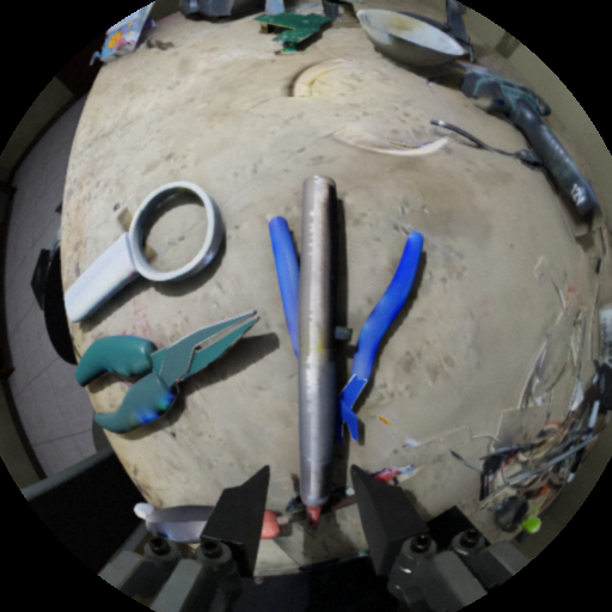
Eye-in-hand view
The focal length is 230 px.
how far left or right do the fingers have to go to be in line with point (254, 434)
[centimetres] 3.3cm to the left.
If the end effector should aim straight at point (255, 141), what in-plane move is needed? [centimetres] 3.7cm to the left / 19.2cm up.
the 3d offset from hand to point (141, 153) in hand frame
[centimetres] 13.6cm to the left / 20.6cm up / 0.6cm forward.
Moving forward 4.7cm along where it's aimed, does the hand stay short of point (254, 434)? No.
